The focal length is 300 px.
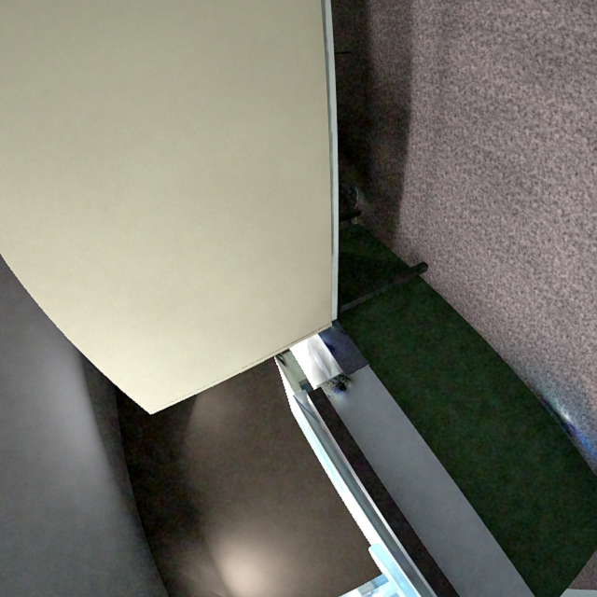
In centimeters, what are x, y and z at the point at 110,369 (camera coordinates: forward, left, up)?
(84.1, 62.7, -23.8)

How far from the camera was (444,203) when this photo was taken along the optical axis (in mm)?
1201

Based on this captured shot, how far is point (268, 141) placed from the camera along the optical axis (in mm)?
663

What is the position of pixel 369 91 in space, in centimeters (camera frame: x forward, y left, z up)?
(126.6, -37.2, 107.6)

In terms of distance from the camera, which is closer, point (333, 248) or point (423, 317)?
point (333, 248)

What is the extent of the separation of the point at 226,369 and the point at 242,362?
0.076 meters

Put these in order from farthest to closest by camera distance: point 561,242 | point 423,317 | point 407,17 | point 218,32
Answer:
point 423,317
point 407,17
point 561,242
point 218,32

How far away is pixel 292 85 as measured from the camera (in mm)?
589

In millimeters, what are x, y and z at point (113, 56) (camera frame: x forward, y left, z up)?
(359, 356, 465)

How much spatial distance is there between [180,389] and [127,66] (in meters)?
1.085

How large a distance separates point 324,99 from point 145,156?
0.461 m

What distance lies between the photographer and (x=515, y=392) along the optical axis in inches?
41.11

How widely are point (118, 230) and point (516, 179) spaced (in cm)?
124.7

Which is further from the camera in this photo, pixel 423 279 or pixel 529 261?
pixel 423 279

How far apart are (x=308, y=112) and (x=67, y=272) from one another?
728 millimetres

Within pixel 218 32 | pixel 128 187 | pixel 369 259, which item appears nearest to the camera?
pixel 218 32

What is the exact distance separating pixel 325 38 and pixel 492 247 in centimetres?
99.2

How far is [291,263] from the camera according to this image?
3.204 ft

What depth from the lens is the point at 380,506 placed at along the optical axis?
0.803 metres

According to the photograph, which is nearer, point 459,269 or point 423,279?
point 459,269

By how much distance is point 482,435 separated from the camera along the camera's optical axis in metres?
0.952

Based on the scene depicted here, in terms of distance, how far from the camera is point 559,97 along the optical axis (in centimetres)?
50.1

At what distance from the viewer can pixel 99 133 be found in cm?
44.8
